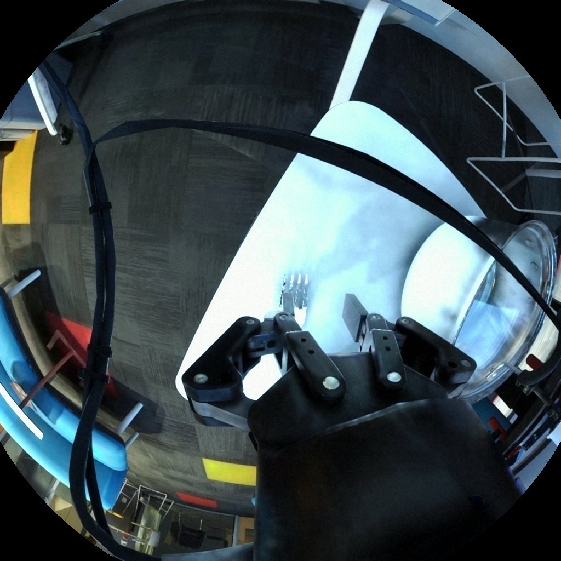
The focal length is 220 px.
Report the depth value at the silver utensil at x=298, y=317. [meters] 0.207 meters
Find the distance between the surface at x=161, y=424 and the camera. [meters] 1.222 meters
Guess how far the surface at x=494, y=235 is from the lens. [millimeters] 104 millimeters
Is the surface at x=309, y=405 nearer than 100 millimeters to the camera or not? yes
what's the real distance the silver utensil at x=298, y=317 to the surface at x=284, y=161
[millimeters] 682 millimeters
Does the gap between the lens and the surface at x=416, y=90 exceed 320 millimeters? yes
